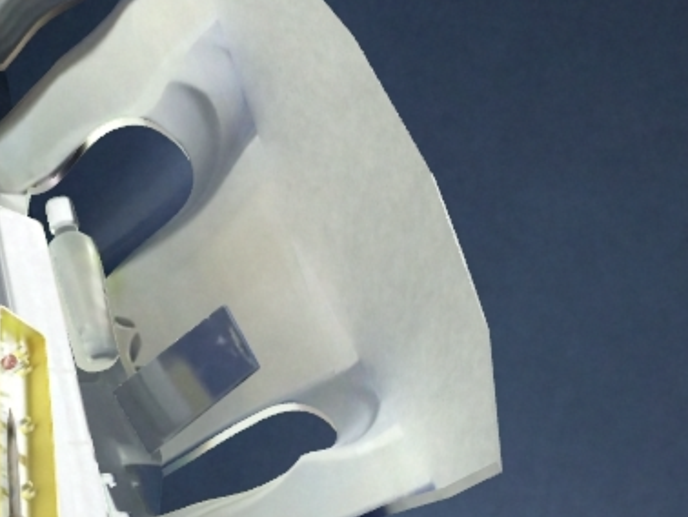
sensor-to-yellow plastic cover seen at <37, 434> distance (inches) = 28.3
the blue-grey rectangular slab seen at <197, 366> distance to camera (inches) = 36.1
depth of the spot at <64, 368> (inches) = 33.3
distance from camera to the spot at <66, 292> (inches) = 36.1
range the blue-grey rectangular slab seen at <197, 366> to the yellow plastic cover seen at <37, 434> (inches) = 8.8
